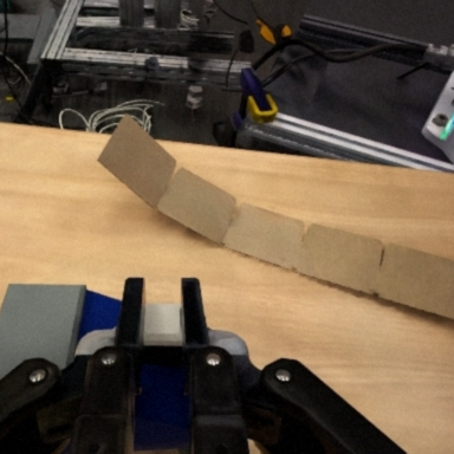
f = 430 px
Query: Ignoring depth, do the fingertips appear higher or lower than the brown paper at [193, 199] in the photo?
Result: Lower
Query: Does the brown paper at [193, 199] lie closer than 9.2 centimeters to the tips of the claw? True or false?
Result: False
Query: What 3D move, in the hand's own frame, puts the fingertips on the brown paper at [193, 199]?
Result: Right: 1.9 centimeters, down: 2.4 centimeters and forward: 14.0 centimeters
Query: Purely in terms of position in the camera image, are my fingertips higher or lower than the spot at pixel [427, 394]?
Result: Higher
